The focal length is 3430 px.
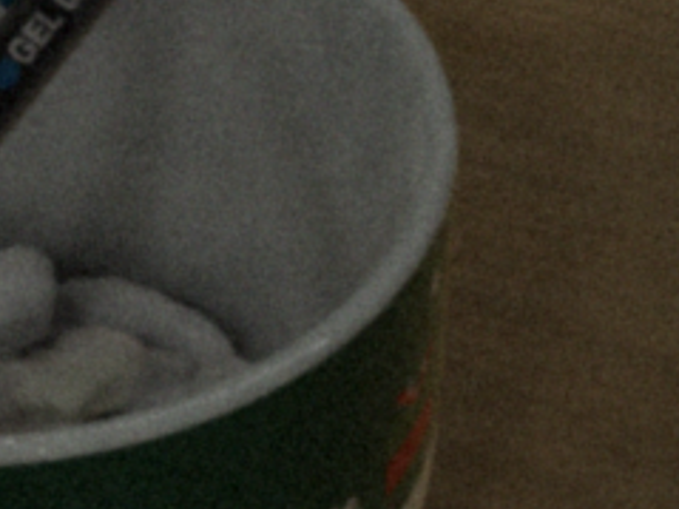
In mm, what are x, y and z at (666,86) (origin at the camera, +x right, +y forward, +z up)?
(56, 588, 29)

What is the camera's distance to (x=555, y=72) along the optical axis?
590 mm

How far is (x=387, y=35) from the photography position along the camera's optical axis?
0.457 meters

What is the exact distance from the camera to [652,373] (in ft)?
1.754

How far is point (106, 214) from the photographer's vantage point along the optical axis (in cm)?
51.7

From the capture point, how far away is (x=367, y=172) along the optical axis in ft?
1.563

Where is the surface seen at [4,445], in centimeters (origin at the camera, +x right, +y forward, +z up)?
(-3.9, 39.5, -2.2)

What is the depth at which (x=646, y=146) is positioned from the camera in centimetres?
57.6

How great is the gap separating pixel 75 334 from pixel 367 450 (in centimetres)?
7.8

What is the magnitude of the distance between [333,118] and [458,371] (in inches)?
2.71

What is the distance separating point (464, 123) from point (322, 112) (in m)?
0.101

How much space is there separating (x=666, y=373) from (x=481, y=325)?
0.030m

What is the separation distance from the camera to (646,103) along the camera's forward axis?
1.917 ft

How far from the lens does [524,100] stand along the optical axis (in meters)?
0.585

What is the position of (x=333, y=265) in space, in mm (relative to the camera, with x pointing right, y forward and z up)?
(-1, 496, -2)

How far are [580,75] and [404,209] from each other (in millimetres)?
133

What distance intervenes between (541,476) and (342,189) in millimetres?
61

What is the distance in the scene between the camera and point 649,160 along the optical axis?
1.880 ft
